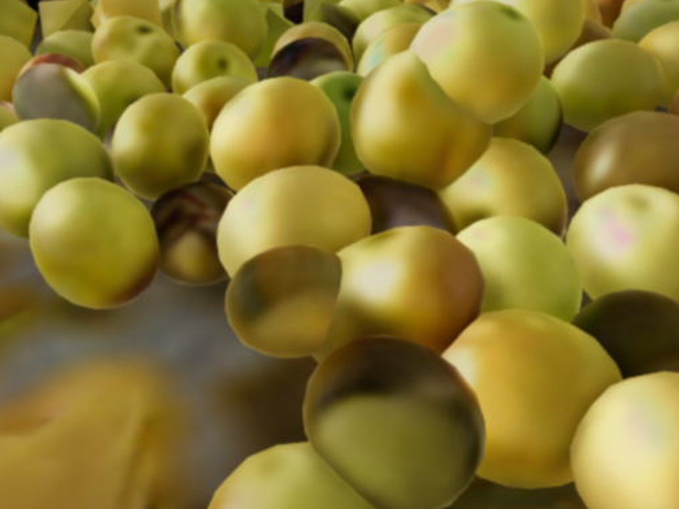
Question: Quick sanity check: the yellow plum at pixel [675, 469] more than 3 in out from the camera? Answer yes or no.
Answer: yes

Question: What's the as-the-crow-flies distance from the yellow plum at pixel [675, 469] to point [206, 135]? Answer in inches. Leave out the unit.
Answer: 6.3

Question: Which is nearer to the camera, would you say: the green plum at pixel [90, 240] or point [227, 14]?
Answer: green plum at pixel [90, 240]

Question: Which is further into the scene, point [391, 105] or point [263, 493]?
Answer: point [391, 105]

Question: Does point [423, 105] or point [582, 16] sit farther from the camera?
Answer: point [582, 16]

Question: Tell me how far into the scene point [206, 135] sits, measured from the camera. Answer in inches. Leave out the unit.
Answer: 8.6

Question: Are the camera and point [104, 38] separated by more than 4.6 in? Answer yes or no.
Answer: yes

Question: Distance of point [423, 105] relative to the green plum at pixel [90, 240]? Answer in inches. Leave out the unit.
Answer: 3.8

